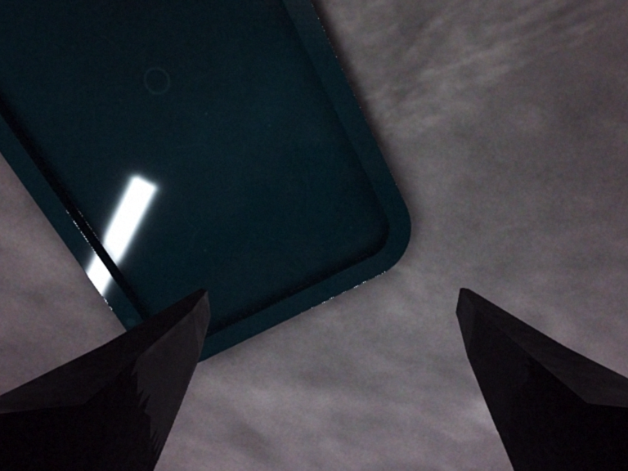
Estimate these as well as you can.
**What depth does the camera see point 37,301 at? Answer in centimetres.**
Depth: 21.9 centimetres.

**How long would a straight line from point 395,95 to point 126,271 be? Answer in centimetres.**
About 16.8 centimetres apart.

**Work out how far point 261,453 is from the camera's viewpoint. Answer in centimetres.**
It's 23.8 centimetres away.

